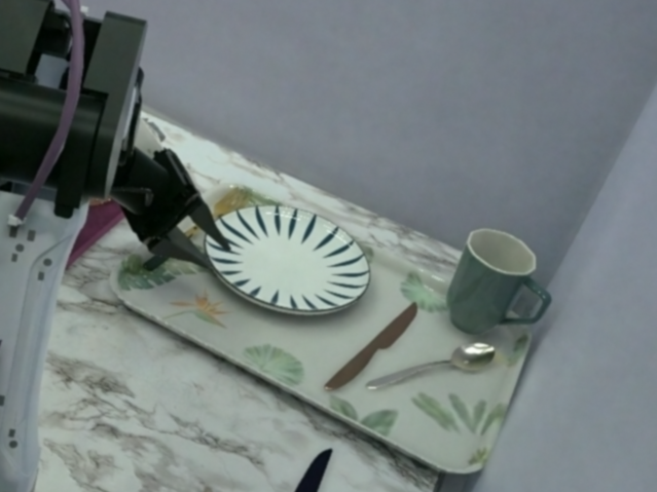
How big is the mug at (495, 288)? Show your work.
True size: about 11.7 cm
Edge pixels: (483, 229), (503, 325)
Size in the image = sqrt((503 - 483)^2 + (325 - 229)^2) = 98 px
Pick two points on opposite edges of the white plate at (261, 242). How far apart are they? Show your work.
True size: about 20.9 cm
Edge pixels: (203, 238), (369, 280)
Size in the image = sqrt((369 - 203)^2 + (280 - 238)^2) = 171 px
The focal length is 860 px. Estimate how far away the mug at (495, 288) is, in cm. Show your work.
Depth = focal length * true size / size in the image = 860 * 11.7 / 98 = 102.7 cm
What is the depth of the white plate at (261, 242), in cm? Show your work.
Depth = focal length * true size / size in the image = 860 * 20.9 / 171 = 105.1 cm
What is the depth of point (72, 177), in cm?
50.7
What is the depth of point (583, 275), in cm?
89.8
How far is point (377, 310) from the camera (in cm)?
104.2
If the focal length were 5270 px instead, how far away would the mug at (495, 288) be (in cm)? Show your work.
Depth = focal length * true size / size in the image = 5270 * 11.7 / 98 = 629.2 cm
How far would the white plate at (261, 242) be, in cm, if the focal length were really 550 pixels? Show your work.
Depth = focal length * true size / size in the image = 550 * 20.9 / 171 = 67.2 cm
